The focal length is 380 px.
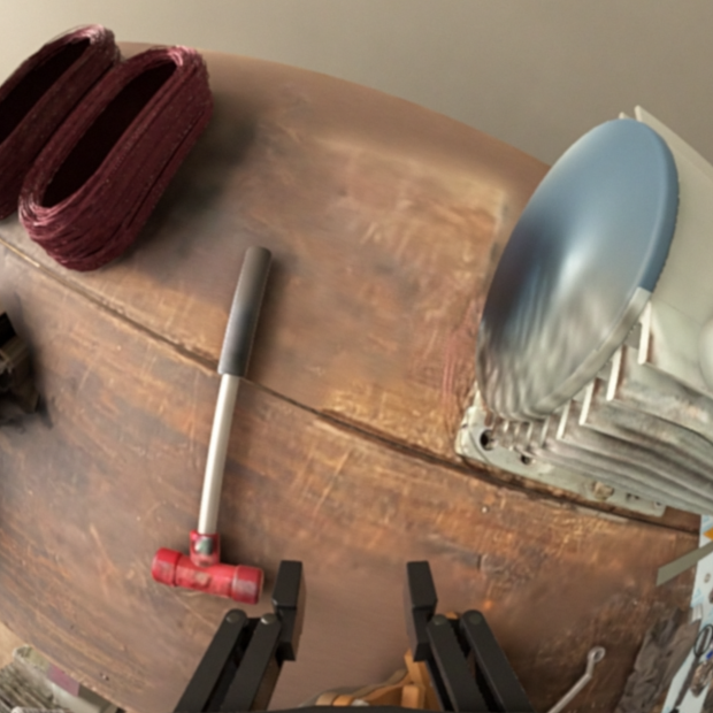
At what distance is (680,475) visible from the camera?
0.179m

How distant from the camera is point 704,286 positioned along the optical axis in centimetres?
13.0

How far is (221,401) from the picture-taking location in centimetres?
27.7

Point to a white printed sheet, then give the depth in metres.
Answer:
[706, 565], 0.302 metres

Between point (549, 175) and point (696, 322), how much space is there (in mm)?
179

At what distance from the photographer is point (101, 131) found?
0.296 m

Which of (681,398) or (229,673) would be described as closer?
(229,673)

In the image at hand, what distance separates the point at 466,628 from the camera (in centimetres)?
8.4

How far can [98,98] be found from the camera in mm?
264

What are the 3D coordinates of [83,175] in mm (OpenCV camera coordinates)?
(-300, -190, 301)

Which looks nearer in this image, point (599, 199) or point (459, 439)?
point (599, 199)

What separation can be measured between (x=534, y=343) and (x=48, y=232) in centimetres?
38.2

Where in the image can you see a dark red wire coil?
[105, 207]

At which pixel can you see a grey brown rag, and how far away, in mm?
(675, 606), 287 mm

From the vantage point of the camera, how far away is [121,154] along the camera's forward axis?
248 mm

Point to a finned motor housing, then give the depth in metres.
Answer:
[613, 276], 0.151 metres

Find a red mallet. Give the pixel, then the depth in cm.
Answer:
(208, 567), 24.3 cm

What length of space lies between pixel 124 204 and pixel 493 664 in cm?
38.1

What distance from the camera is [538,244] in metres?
0.245

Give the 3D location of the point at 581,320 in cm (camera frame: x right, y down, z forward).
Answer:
(11.6, -1.7, 17.0)

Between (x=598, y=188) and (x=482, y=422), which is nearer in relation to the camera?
(x=598, y=188)

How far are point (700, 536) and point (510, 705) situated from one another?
0.515m
